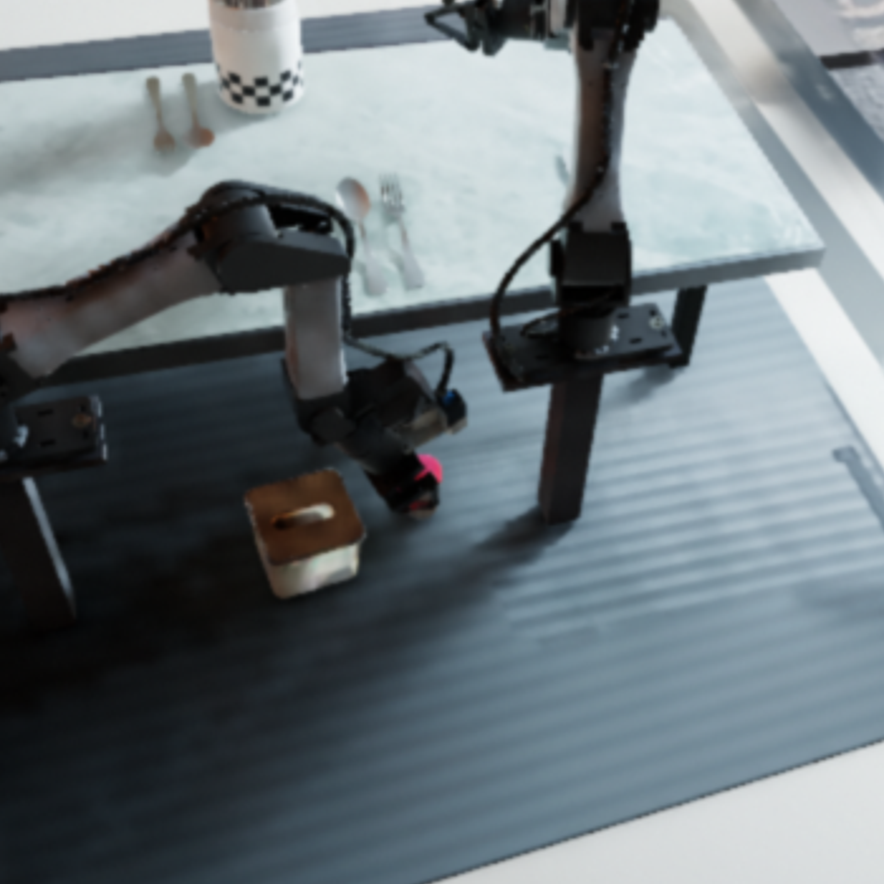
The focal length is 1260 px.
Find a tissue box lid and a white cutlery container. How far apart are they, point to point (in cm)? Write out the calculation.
Tissue box lid: at (274, 501), depth ≈ 152.0 cm
White cutlery container: at (246, 74), depth ≈ 159.0 cm
Difference in the image plane ≈ 53.4 cm
Depth difference = 159.0 - 152.0 = 7.0 cm
Total distance = √(difference in the image plane² + depth difference²) = √(53.4² + 7.0²) = 53.9 cm
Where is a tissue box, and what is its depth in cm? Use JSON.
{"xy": [344, 559], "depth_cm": 152.2}
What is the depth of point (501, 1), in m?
1.54
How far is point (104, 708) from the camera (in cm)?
141.8
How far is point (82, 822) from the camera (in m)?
1.33
